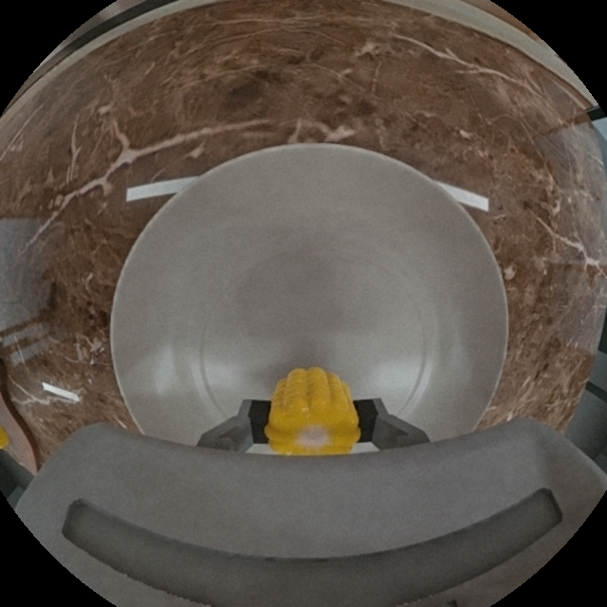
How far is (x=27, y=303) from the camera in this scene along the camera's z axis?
0.456 ft

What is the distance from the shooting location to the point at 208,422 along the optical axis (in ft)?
0.511

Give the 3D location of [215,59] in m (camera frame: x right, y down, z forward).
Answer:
(-0.064, -0.178, 0.107)

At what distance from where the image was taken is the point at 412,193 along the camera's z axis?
4.21 inches

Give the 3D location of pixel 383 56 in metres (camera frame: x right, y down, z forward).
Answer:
(0.060, -0.185, 0.109)

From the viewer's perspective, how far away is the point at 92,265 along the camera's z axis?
5.38 inches

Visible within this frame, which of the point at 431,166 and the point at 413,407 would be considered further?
the point at 413,407

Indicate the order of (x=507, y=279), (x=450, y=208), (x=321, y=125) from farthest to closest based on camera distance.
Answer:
(x=507, y=279) → (x=321, y=125) → (x=450, y=208)

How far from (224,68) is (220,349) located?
0.649 ft

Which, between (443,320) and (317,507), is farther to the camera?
(443,320)

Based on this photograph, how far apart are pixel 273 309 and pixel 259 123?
11.7 centimetres

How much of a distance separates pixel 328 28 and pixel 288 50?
0.144 ft

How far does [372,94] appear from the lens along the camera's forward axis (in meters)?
0.118

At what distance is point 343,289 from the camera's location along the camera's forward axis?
14.1cm

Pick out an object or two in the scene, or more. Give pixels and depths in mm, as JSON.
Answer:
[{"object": "yellow corn chunk", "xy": [303, 402], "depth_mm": 98}]

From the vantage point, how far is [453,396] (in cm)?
14.8

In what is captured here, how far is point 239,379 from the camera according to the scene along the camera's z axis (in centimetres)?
15.1

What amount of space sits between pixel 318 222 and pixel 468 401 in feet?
0.526
